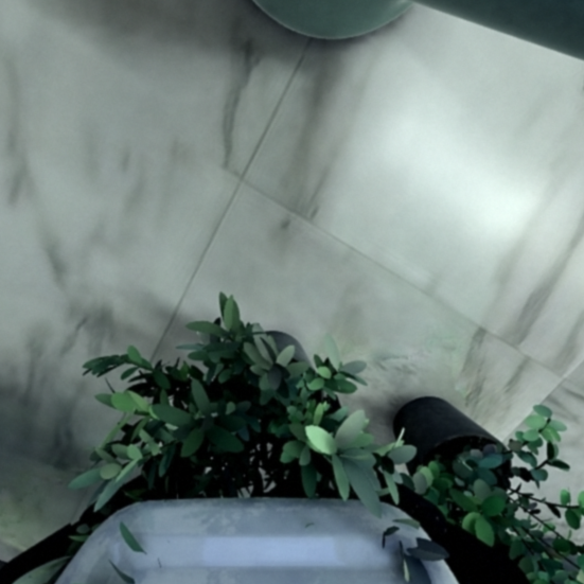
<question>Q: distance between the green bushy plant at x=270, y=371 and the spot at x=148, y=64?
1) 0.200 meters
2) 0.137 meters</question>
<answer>1) 0.200 meters</answer>
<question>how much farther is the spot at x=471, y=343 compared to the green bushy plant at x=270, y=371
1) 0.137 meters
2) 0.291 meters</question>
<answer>1) 0.137 meters</answer>
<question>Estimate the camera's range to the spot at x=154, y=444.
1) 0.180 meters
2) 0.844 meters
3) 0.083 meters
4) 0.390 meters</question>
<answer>3) 0.083 meters</answer>
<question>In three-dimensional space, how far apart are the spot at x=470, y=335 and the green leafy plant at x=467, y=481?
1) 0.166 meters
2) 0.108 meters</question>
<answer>2) 0.108 meters</answer>
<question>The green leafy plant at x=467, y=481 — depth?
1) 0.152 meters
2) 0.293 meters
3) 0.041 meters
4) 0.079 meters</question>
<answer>1) 0.152 meters</answer>
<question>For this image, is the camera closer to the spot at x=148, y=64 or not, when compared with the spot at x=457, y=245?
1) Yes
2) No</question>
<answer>1) Yes</answer>
